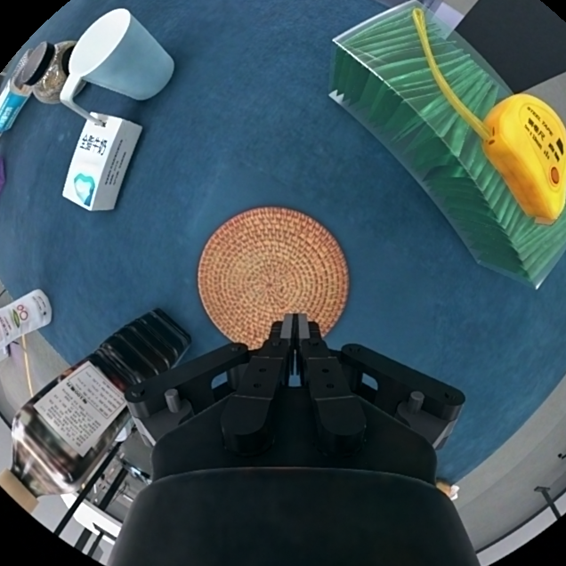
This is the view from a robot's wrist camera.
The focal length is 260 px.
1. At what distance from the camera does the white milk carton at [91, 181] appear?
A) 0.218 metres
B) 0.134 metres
A
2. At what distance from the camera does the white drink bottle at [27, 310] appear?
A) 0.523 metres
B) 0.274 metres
B
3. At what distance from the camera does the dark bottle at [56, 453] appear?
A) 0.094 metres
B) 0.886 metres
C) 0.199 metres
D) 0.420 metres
A
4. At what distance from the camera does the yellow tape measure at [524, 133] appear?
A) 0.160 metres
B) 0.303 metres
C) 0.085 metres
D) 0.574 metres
C
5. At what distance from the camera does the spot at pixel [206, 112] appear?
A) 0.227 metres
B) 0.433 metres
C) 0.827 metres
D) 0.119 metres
A
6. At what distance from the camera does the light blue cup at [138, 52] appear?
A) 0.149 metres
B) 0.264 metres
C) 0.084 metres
A
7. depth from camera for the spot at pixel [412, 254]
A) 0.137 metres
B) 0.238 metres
B
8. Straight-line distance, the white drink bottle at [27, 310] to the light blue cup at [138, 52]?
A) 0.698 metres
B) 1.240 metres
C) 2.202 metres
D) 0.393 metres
D
